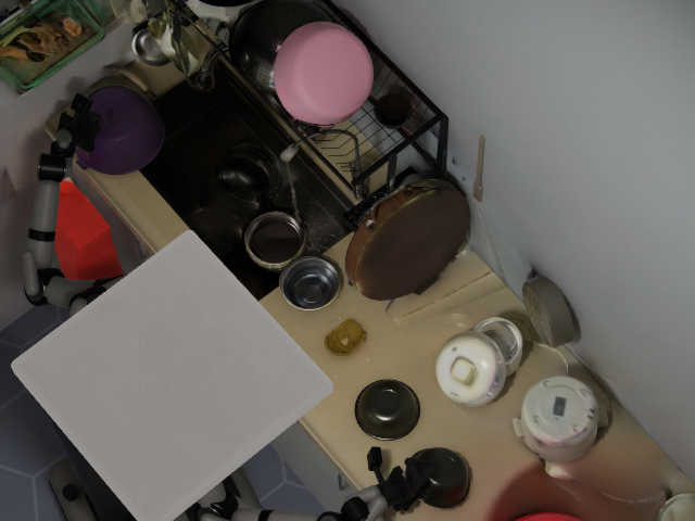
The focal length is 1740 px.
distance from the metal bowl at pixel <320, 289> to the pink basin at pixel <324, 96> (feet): 1.9
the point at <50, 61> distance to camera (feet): 14.0
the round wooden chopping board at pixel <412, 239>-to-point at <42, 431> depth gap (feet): 3.0
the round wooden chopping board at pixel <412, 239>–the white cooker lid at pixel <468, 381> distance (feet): 1.2
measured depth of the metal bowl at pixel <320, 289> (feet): 13.8
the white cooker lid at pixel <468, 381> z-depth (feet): 13.1
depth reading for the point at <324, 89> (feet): 12.5
